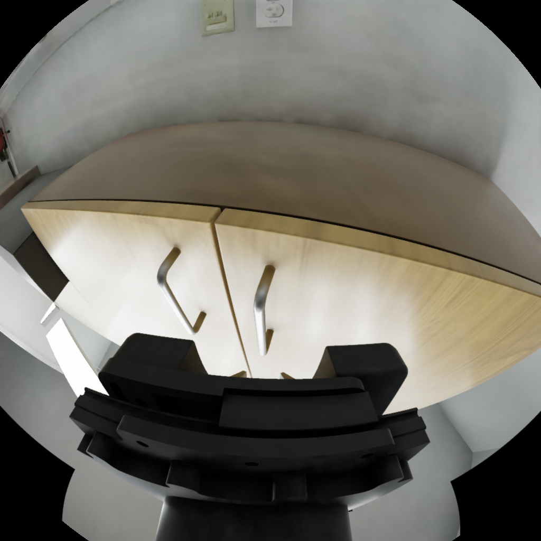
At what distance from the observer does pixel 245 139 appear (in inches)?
11.11

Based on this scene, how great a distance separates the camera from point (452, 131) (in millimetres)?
271

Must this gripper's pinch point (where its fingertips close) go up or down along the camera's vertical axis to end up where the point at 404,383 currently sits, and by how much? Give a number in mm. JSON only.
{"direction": "down", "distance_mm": 106}

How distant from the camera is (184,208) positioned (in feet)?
0.519

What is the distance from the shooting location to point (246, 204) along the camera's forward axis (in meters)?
0.159

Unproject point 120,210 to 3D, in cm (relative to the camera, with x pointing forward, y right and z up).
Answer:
(16.4, -13.4, 5.4)

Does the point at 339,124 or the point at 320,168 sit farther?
the point at 339,124

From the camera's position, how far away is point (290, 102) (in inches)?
13.38

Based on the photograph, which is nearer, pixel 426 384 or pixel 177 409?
pixel 177 409

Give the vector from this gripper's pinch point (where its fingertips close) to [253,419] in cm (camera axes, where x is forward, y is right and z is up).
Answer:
(-11.8, 0.2, 5.1)

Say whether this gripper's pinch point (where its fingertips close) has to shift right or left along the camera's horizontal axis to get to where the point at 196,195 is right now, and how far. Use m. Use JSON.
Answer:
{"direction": "left", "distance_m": 0.055}

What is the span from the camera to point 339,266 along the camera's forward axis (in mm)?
145

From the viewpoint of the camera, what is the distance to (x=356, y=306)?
0.172 metres

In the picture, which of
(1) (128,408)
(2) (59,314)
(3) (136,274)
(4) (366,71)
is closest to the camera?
(1) (128,408)

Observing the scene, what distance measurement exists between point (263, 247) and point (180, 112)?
46.1cm

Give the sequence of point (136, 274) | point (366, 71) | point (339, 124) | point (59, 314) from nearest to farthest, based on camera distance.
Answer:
point (136, 274)
point (366, 71)
point (339, 124)
point (59, 314)

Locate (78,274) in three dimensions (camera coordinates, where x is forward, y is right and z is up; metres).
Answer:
(0.322, -0.370, -0.008)

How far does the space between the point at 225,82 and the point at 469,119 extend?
1.599 ft

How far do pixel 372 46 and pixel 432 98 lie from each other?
0.142m

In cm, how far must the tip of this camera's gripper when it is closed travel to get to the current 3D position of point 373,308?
10.2

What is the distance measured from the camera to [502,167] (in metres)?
0.260

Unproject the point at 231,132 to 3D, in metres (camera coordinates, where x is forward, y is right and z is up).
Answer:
(0.319, -0.065, 0.228)

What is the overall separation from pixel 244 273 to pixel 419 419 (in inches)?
6.15

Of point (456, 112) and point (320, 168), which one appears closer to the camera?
point (320, 168)

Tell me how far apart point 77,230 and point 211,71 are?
0.383 metres

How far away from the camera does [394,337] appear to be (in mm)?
193

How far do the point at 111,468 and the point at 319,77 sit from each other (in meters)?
0.485
